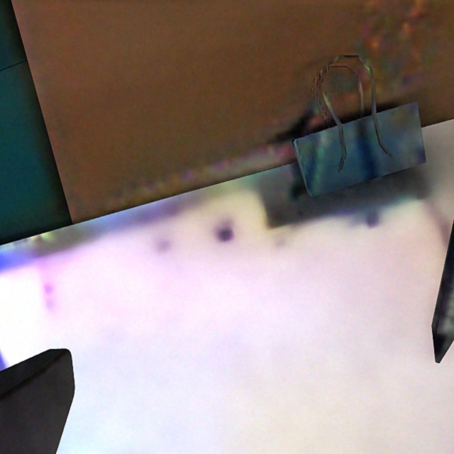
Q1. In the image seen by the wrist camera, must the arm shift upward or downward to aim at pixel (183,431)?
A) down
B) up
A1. A) down

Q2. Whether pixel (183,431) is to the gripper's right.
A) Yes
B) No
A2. B) No

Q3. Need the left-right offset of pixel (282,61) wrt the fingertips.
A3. right: 6 millimeters

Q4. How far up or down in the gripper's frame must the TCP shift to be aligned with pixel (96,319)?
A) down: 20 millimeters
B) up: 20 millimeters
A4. A) down: 20 millimeters

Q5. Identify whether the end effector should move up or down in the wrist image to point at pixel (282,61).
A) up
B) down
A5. A) up

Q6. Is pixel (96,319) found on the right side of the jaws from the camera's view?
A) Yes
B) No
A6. B) No

